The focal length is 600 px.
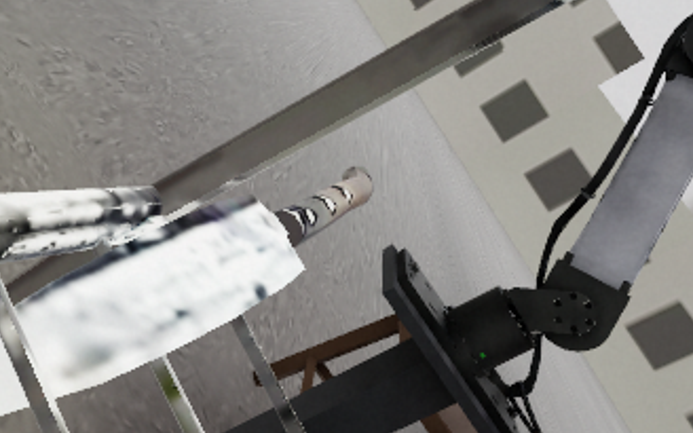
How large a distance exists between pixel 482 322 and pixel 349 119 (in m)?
0.394

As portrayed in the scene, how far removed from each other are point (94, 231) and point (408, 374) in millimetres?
439

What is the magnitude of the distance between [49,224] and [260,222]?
0.377 feet

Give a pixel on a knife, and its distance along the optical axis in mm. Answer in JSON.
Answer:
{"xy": [148, 305], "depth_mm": 193}

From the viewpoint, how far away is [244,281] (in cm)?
24.1

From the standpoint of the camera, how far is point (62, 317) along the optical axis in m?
0.164

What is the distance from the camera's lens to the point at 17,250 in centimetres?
15.8

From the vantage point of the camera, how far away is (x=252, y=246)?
259 mm

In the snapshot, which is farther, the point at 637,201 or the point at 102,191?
the point at 637,201

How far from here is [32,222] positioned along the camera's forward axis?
0.162 metres

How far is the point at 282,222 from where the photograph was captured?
0.288 m

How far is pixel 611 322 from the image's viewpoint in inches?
20.81

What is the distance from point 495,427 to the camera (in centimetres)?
58.8

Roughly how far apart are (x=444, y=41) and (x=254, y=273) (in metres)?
0.120

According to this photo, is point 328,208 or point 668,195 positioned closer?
point 328,208

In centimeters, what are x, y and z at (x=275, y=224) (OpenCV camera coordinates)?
(-3.4, 0.3, 28.4)

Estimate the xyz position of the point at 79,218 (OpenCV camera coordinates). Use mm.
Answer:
(-84, 0, 182)

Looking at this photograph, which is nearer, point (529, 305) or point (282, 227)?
point (282, 227)
